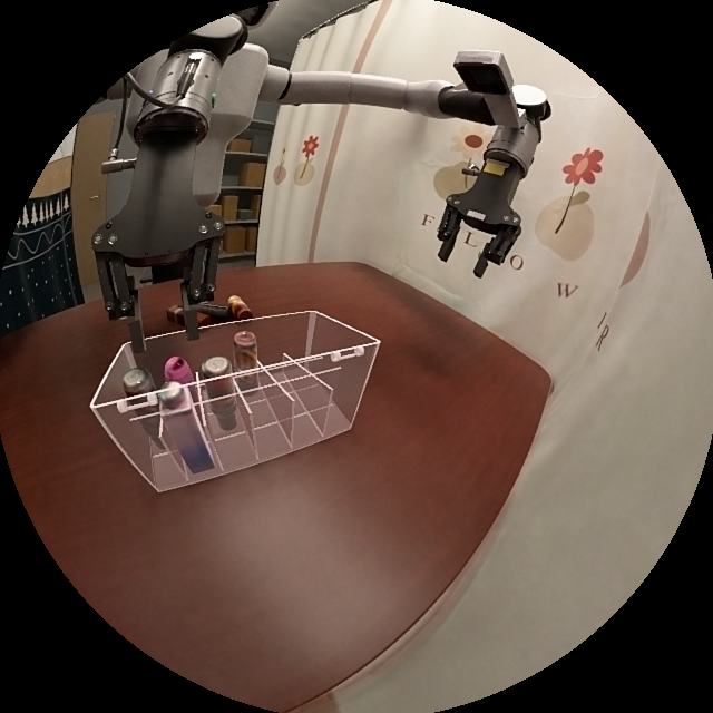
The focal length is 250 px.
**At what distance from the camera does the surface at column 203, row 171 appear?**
31.6 cm

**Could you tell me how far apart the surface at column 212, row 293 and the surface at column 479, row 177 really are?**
29.3 cm

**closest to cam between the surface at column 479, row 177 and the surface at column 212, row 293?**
The surface at column 212, row 293

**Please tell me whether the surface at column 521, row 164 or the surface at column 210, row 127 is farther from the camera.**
The surface at column 210, row 127

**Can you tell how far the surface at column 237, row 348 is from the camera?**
18.5 cm

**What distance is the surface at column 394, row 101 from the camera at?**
34.4 cm

